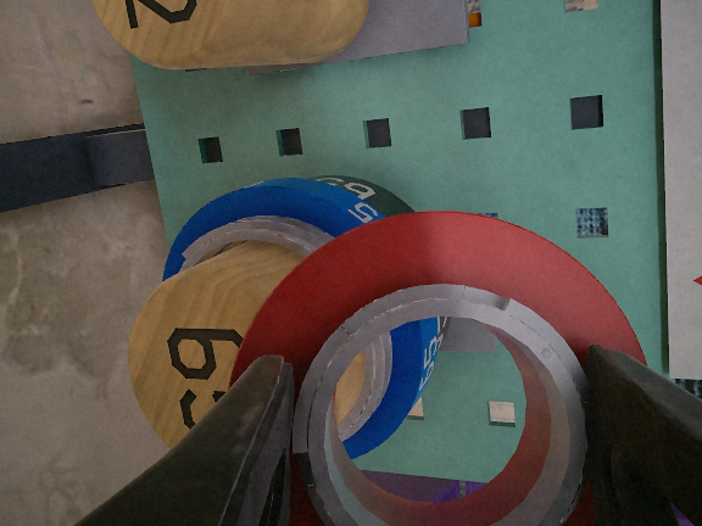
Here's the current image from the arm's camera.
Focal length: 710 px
camera depth of point (516, 497) (centimetres): 10.8
point (269, 259) to point (516, 497) dist (centimetres): 8.2
point (166, 78) vs point (211, 208) depth delta (centimetres): 4.6
point (440, 177) depth value (centimetres): 20.7
